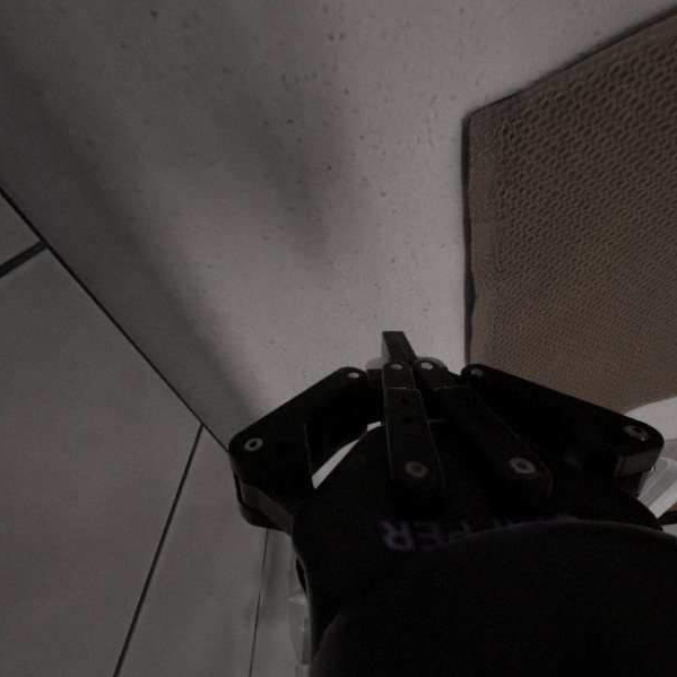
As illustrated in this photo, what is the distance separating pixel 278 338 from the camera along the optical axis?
0.858ft

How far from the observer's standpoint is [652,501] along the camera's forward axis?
505mm

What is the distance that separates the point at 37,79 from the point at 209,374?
0.210m

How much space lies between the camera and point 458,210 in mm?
198

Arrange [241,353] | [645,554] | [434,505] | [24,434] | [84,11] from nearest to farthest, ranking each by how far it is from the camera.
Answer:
1. [645,554]
2. [434,505]
3. [84,11]
4. [24,434]
5. [241,353]

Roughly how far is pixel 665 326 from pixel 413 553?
1.094 ft

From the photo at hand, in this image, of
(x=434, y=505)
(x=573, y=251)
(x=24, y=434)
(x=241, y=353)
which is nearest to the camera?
(x=434, y=505)

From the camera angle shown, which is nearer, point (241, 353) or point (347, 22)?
point (347, 22)

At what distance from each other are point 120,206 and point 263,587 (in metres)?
0.438

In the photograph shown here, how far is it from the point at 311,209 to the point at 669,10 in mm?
190

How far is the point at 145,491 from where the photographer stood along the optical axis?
24.1cm

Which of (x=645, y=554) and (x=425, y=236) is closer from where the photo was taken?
(x=645, y=554)

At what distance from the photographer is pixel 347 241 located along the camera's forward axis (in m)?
0.209

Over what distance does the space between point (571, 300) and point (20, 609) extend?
1.254ft

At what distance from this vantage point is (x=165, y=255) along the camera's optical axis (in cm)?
21.1

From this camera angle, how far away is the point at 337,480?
0.268 ft

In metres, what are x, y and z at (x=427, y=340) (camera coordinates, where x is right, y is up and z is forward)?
(0.076, -0.001, 0.269)

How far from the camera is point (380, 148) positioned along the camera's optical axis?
0.571 feet

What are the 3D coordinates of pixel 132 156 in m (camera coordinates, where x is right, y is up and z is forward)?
(-0.113, 0.100, 0.172)

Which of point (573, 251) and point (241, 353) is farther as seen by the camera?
point (241, 353)

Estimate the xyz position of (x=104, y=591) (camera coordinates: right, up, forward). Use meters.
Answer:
(-0.144, -0.156, 0.197)

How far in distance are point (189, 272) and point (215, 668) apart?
341 millimetres

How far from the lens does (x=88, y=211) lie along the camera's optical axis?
0.191m
